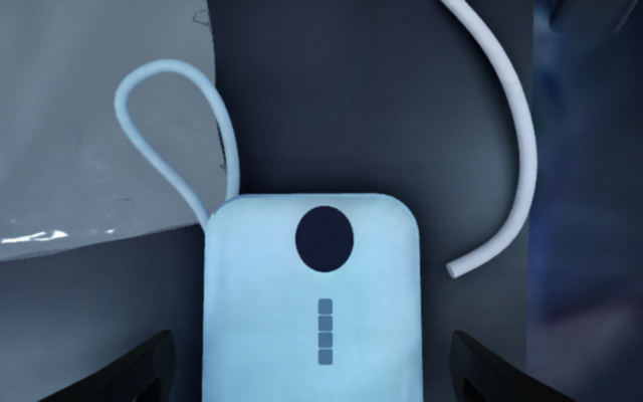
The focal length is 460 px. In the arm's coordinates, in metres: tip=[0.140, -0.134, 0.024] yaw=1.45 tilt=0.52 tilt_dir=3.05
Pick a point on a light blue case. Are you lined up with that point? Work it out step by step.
Light blue case: at (328, 286)
Going straight down, the gripper lands at: (314, 331)
Offset right in the image ≈ 0.005 m
Offset up in the image ≈ 0.019 m
Image right, in the arm's axes = (cos(yaw), sin(yaw)) = (cos(1.45), sin(1.45)) = (0.121, 0.993)
Image up, in the arm's axes = (-sin(yaw), cos(yaw)) = (-0.993, 0.121)
Move = offset right × image right + offset up × image up = 0.005 × (0.121, 0.993) + 0.019 × (-0.993, 0.121) = (-0.018, 0.007) m
New position = tip + move = (0.140, -0.134) + (-0.018, 0.007) = (0.122, -0.127) m
Length of the move = √((-0.018)² + 0.007²) = 0.019 m
Lined up (within 0.02 m)? 0.019 < 0.02, so yes
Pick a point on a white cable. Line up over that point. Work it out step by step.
White cable: at (522, 200)
Going straight down, the gripper lands at: (314, 331)
Offset right in the image ≈ 0.077 m
Offset up in the image ≈ 0.049 m
Image right, in the arm's axes = (cos(yaw), sin(yaw)) = (cos(1.45), sin(1.45)) = (0.121, 0.993)
Image up, in the arm's axes = (-sin(yaw), cos(yaw)) = (-0.993, 0.121)
Move = offset right × image right + offset up × image up = 0.077 × (0.121, 0.993) + 0.049 × (-0.993, 0.121) = (-0.039, 0.082) m
New position = tip + move = (0.140, -0.134) + (-0.039, 0.082) = (0.101, -0.052) m
Length of the move = √((-0.039)² + 0.082²) = 0.091 m
Lined up before the move (within 0.02 m)? 0.091 ≥ 0.02, so no
